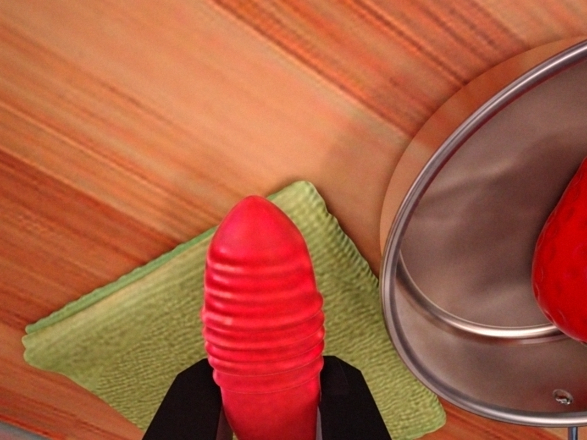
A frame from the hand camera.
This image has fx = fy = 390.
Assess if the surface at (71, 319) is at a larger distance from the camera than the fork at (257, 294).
Yep.
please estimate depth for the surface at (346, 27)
Depth: 3.4in.
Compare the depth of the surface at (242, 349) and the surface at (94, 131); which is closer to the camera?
That's the surface at (242, 349).
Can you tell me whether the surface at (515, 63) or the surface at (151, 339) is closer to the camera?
The surface at (515, 63) is closer to the camera.
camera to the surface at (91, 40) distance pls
Depth: 3.5in.
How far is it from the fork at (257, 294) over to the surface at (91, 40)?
The distance is about 2.8in.
